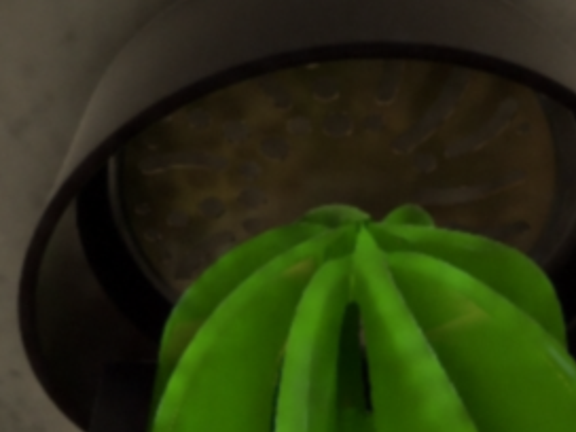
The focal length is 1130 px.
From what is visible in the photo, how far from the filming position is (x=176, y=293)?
19.2cm

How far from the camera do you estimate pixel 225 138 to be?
17.3 cm

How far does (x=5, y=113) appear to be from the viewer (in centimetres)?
17.6

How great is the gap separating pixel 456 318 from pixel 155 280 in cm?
7.8

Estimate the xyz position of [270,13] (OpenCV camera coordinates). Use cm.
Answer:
(-0.2, -2.5, 14.0)

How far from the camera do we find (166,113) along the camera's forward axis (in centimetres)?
13.0

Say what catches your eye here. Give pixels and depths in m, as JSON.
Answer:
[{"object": "dark round bowl", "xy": [363, 9], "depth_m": 0.138}]

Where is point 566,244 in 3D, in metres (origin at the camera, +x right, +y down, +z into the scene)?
(0.046, 0.005, 0.184)

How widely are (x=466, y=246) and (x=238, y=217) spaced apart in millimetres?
60

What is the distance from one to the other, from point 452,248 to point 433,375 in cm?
1.9

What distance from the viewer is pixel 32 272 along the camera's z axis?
0.470 ft

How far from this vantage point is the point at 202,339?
0.125m

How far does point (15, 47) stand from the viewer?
0.169m

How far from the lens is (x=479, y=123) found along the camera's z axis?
17.1cm
